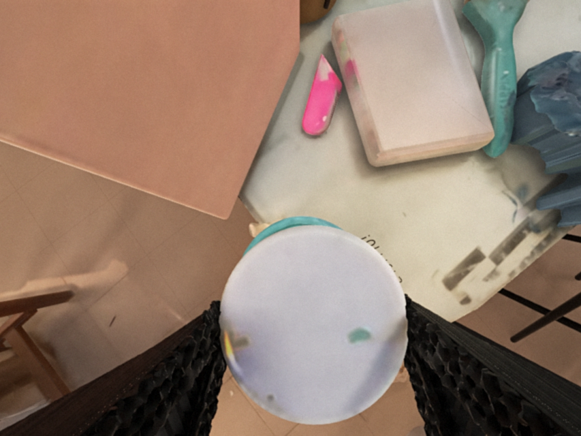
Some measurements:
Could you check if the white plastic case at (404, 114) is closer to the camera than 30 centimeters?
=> Yes
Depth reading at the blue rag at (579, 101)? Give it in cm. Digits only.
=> 14.7
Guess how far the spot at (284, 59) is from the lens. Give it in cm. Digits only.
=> 17.6
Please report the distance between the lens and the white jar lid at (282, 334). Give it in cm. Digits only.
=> 8.2
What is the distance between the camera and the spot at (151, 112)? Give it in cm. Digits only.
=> 8.0
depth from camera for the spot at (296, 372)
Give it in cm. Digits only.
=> 8.1
